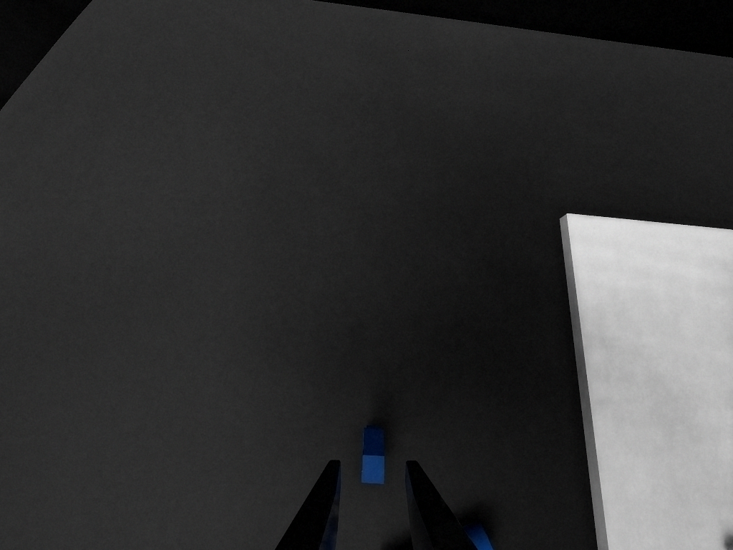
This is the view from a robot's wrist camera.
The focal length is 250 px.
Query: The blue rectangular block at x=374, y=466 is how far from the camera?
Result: About 10.3 centimetres from the camera.
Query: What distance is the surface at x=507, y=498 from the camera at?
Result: I'd estimate 12.2 centimetres.
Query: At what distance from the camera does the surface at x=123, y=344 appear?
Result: 14.3 centimetres.
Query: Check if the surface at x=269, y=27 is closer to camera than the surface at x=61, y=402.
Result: No.
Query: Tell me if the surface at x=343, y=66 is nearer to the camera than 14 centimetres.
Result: No.
